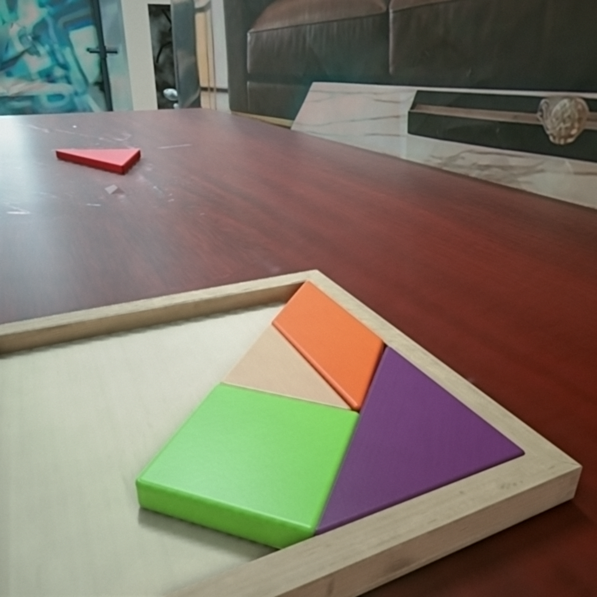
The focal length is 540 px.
Query: I need the actual distance from the spot at x=156, y=288 to the spot at x=170, y=480, not the on-screen one.
a. 16.1 centimeters b. 7.5 centimeters
Result: a. 16.1 centimeters
Query: Between the spot at x=306, y=333 and the spot at x=405, y=287, how far is it?
a. 14.1 centimeters b. 9.7 centimeters
Result: b. 9.7 centimeters
Query: Depth of the spot at x=405, y=287 from the viewer?
a. 51.8 centimeters b. 29.0 centimeters
Result: b. 29.0 centimeters
Query: Give the 3D distance separating the spot at x=505, y=559 and the spot at x=324, y=165.
a. 74.7 centimeters b. 50.5 centimeters
Result: b. 50.5 centimeters
Query: How far back from the lens is the spot at x=170, y=480?
a. 14.0 centimeters b. 63.3 centimeters c. 134.8 centimeters d. 29.7 centimeters
Result: a. 14.0 centimeters
Query: Which is further off, the spot at x=324, y=165 or the spot at x=306, y=333?
a. the spot at x=324, y=165 b. the spot at x=306, y=333
Result: a. the spot at x=324, y=165
Query: Relative to the camera, is the spot at x=100, y=374 nearer than the spot at x=505, y=559?
a. No b. Yes
Result: a. No
